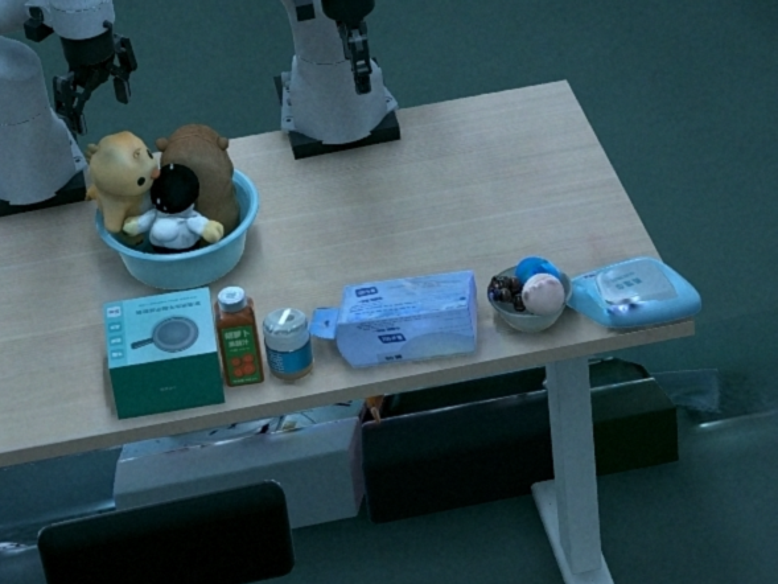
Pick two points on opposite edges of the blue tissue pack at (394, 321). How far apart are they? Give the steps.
Actual size ≈ 11.9 cm
Endpoints: (389, 280), (399, 363)
Apparent size = √((399 − 389)² + (363 − 280)²) = 84 px
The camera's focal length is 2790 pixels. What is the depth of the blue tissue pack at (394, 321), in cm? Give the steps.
Depth = focal length × actual size / apparent size = 2790 × 11.9 / 84 = 395.2 cm
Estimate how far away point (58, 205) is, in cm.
435.8
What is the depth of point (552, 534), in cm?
473.3
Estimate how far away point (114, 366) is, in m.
3.884
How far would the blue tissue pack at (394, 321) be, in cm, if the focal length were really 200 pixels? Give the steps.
Depth = focal length × actual size / apparent size = 200 × 11.9 / 84 = 28.3 cm
